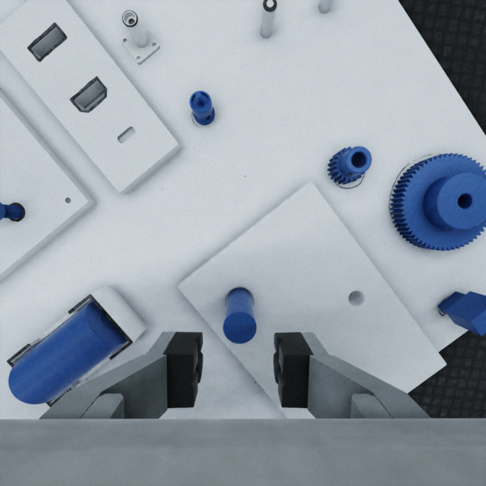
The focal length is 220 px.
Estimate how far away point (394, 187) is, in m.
0.144
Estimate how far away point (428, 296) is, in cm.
15.1
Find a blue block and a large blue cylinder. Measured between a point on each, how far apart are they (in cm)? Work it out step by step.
Blue block: at (472, 319), depth: about 12.7 cm
Large blue cylinder: at (53, 363), depth: about 11.7 cm
Gap across the image: about 23.8 cm
Depth gap = 12.7 - 11.7 = 1.0 cm
Total distance = sqrt(gap across the image^2 + depth gap^2) = sqrt(23.8^2 + 1.0^2) = 23.8 cm
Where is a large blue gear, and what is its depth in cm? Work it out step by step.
Location: (456, 207)
Opposite edges: (437, 155), (437, 250)
Size in the image = 250 - 155 = 95 px
Actual size: about 5.9 cm
Distance from the camera = focal length * actual size / size in the image = 220 * 5.9 / 95 = 13.7 cm
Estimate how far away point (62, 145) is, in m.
0.138
